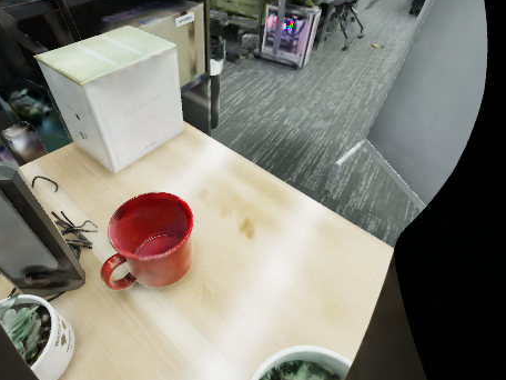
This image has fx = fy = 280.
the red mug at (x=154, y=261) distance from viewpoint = 27.8cm
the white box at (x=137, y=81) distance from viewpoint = 39.6cm
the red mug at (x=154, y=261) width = 8.5cm
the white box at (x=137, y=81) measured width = 19.8cm
